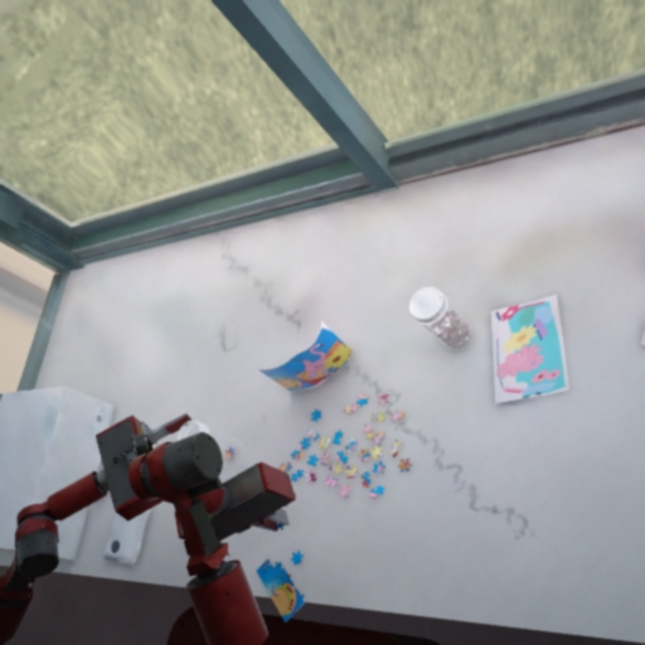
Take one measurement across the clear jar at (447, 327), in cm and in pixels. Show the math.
True span ≈ 4.9 cm
Edge pixels: (438, 338), (460, 314)
Apparent span = √((460 - 438)² + (338 - 314)²) = 33 px
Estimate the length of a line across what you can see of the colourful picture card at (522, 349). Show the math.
True span ≈ 10.1 cm
Edge pixels: (493, 353), (562, 344)
Apparent span = √((562 - 493)² + (353 - 344)²) = 70 px
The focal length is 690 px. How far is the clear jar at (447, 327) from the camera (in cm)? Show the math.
Depth = focal length × true span / apparent span = 690 × 4.9 / 33 = 102.5 cm
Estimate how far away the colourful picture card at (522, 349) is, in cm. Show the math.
Depth = focal length × true span / apparent span = 690 × 10.1 / 70 = 99.6 cm
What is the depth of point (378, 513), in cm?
105.6
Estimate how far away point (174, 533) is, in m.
1.260
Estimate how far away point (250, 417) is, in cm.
127.5
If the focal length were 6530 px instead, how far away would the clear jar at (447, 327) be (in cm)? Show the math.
Depth = focal length × true span / apparent span = 6530 × 4.9 / 33 = 969.6 cm
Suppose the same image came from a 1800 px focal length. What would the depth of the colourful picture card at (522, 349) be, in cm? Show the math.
Depth = focal length × true span / apparent span = 1800 × 10.1 / 70 = 259.7 cm
